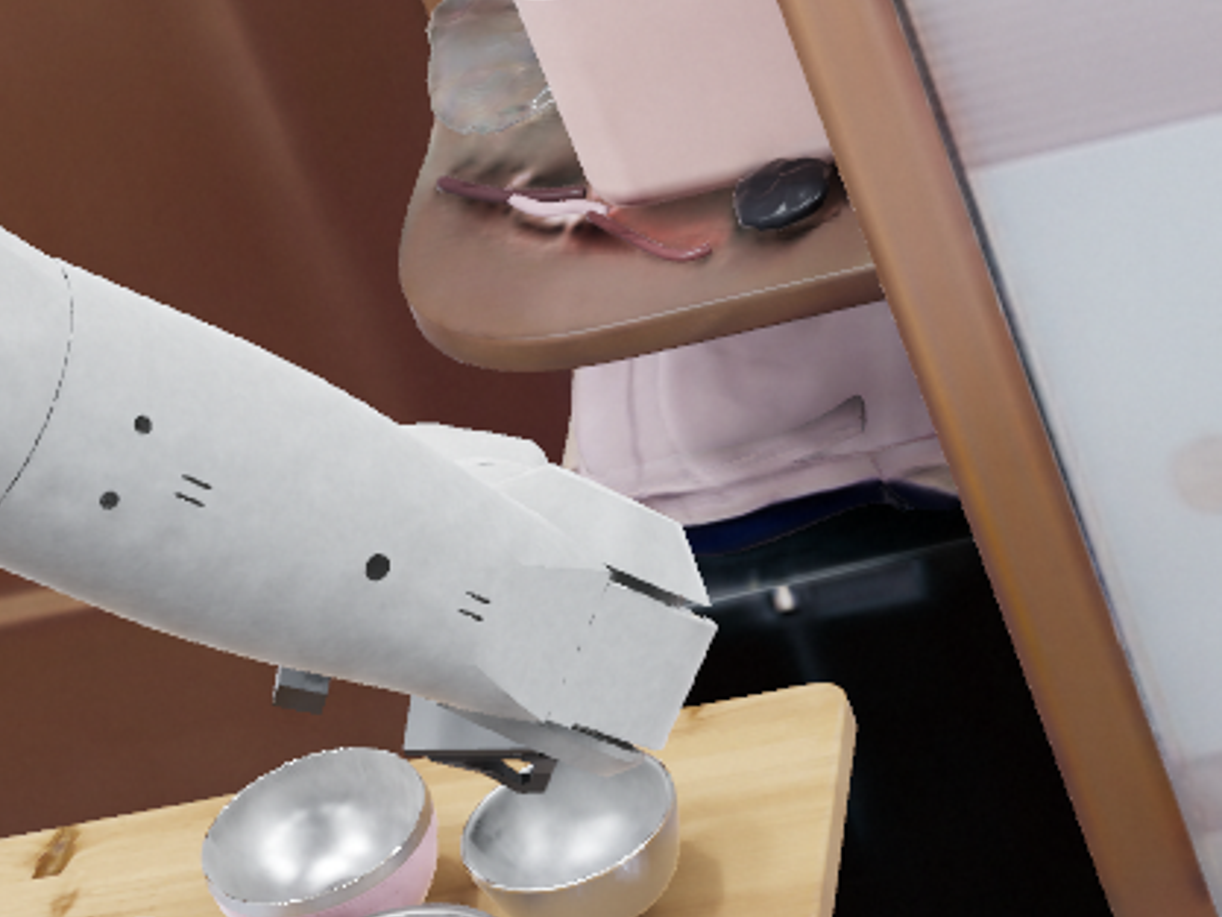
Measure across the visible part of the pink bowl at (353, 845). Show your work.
Real size ~ 12.4 cm
Edges: (208, 889), (433, 803)
Size in the image = sqrt((433 - 208)**2 + (889 - 803)**2) = 241 px
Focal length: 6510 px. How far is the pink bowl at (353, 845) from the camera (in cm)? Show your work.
Distance from the camera = focal length * real size / size in the image = 6510 * 12.4 / 241 = 335.0 cm
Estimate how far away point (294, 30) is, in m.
4.29
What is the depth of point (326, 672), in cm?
246.9
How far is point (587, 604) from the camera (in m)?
2.50
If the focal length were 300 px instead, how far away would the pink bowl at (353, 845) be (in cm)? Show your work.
Distance from the camera = focal length * real size / size in the image = 300 * 12.4 / 241 = 15.4 cm
